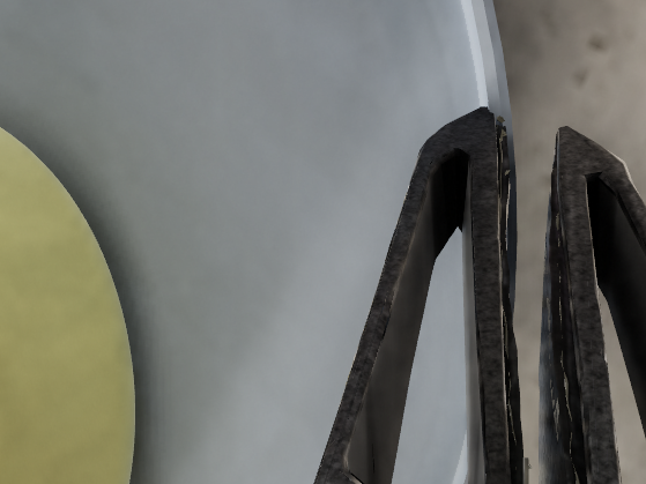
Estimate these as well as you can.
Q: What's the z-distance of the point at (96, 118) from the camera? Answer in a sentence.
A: Its depth is about 19.8 cm.
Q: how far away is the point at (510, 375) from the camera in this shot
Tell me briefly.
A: About 9.1 cm from the camera.
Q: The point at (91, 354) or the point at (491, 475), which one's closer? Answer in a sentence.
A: The point at (491, 475) is closer.
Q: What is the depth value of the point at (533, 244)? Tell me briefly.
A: About 17.6 cm from the camera.
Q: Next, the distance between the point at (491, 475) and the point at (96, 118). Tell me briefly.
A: 13.1 cm
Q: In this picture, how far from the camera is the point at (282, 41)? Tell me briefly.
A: Maybe 17.4 cm.
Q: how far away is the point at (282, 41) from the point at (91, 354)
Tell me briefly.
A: Roughly 5.3 cm in a straight line.
